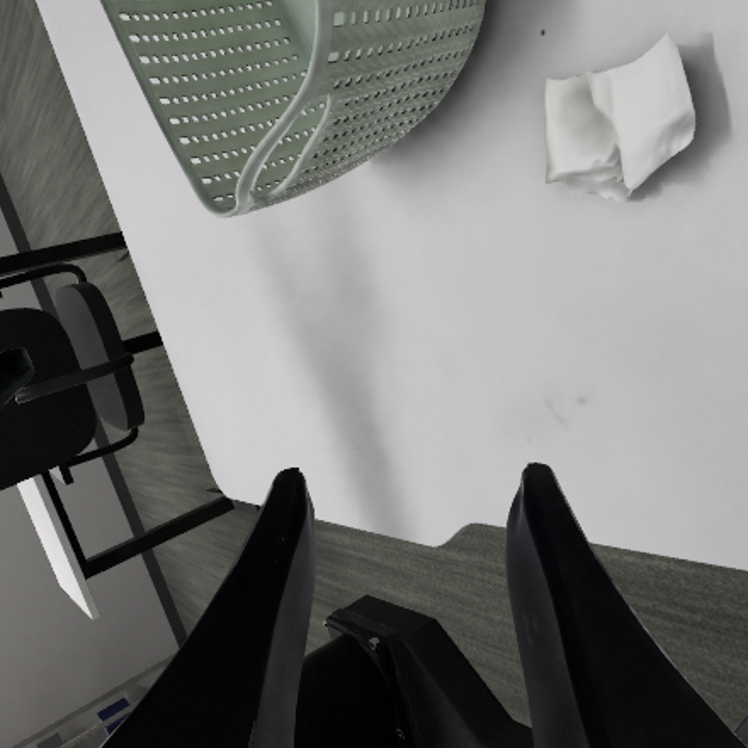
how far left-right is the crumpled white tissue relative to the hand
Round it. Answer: Right by 7 cm
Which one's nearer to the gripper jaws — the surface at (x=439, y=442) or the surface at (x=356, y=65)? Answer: The surface at (x=356, y=65)
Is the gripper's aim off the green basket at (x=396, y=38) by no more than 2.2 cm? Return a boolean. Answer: False
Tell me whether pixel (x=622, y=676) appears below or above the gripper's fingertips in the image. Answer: Below
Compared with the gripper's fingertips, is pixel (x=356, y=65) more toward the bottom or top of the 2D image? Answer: Top
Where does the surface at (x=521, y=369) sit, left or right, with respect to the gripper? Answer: Right
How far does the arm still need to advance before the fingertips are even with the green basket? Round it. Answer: About 17 cm
